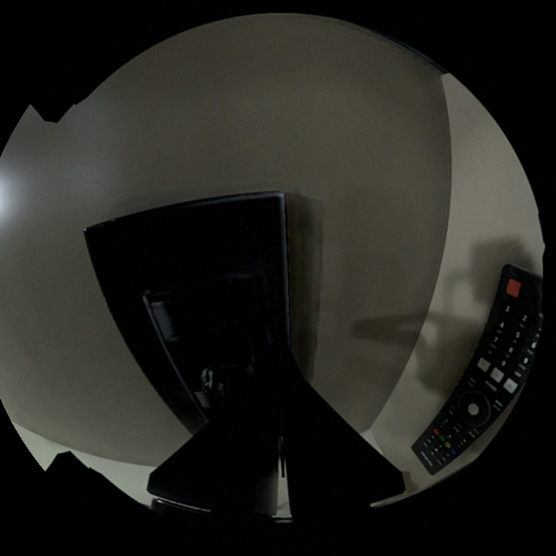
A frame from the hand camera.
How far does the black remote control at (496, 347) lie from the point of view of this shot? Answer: 3.0 in
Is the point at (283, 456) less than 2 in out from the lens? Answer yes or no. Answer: No
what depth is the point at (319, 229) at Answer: 4.1 in
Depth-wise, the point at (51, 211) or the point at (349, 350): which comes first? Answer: The point at (51, 211)
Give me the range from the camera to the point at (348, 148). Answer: 3.5 in
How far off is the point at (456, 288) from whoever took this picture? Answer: 5.0 in
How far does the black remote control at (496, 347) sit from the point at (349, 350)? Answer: 4.4 in
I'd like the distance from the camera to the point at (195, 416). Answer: 5.2 in
